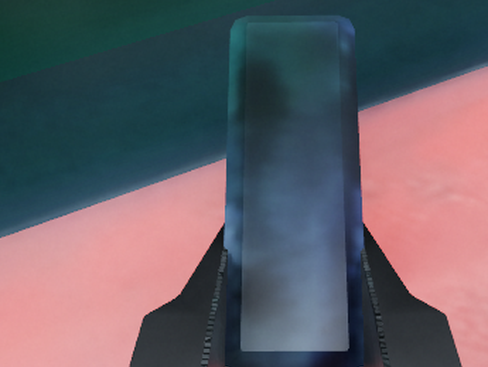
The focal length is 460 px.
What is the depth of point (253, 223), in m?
0.100
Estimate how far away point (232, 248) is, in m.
0.101
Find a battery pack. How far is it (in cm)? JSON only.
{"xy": [290, 162], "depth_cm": 10.4}
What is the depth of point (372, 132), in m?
0.195
